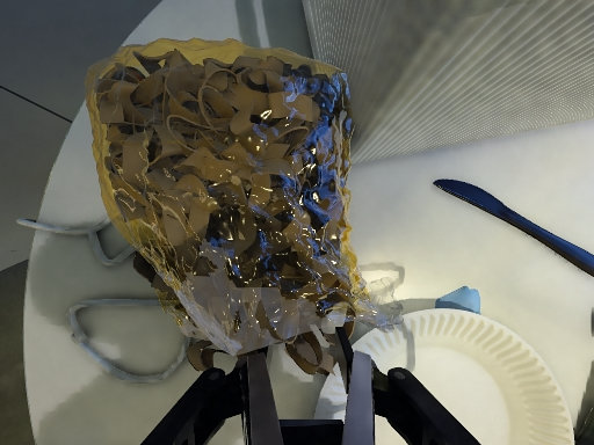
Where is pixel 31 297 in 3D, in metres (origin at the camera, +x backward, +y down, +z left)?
(-0.195, 0.073, 0.260)

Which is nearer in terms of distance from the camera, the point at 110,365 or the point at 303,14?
the point at 110,365

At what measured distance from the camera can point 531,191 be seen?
203 millimetres

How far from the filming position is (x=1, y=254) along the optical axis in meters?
1.076

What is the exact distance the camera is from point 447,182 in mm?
201

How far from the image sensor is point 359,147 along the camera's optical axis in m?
0.156

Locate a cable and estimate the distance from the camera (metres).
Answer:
(96, 358), 0.186 metres

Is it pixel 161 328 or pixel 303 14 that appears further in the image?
pixel 303 14

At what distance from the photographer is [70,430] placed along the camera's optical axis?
0.187 m

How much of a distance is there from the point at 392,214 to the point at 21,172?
1.107 m

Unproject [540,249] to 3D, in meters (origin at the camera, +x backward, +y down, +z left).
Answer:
(-0.199, 0.027, -0.244)

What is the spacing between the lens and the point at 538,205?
202mm

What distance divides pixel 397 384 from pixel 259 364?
73mm

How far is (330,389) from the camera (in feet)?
0.577

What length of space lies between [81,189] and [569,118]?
47.6cm

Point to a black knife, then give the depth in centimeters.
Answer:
(465, 194), 20.0 centimeters

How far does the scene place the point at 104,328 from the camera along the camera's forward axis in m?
0.193

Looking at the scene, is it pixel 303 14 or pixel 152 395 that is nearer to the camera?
pixel 152 395

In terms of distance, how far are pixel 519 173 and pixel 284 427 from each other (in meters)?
0.297
